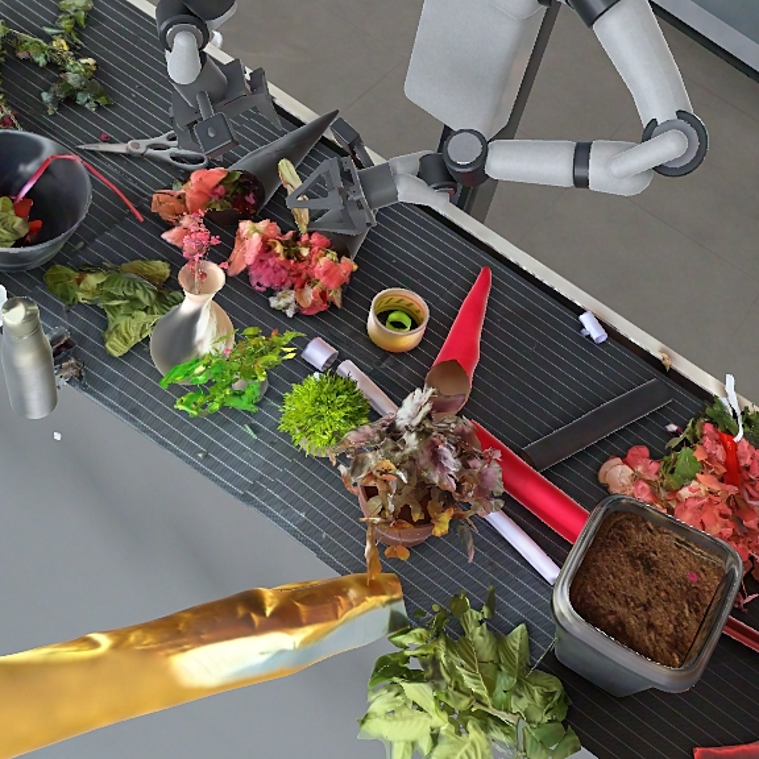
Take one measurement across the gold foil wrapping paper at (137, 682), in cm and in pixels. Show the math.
Real size ≈ 10.1 cm
Edges: (123, 627), (146, 714)
Apparent size = √((146 − 123)² + (714 − 627)²) = 90 px
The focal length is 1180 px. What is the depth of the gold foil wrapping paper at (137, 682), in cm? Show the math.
Depth = focal length × real size / apparent size = 1180 × 10.1 / 90 = 132.4 cm
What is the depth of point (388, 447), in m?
1.48
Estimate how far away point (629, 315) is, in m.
3.06
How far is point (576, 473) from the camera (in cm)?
173.8
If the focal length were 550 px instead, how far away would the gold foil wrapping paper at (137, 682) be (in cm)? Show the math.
Depth = focal length × real size / apparent size = 550 × 10.1 / 90 = 61.7 cm
